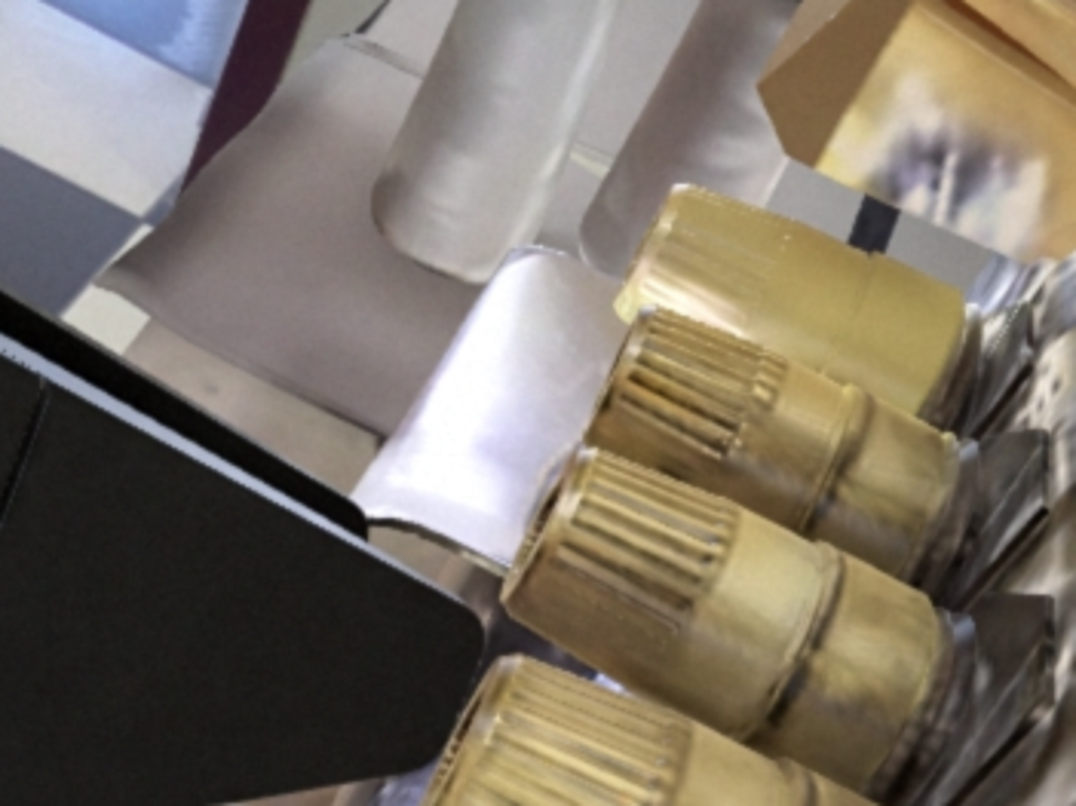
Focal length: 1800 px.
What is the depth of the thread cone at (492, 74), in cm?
51.4
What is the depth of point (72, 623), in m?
0.10
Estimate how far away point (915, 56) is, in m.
0.21
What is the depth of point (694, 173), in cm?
54.9
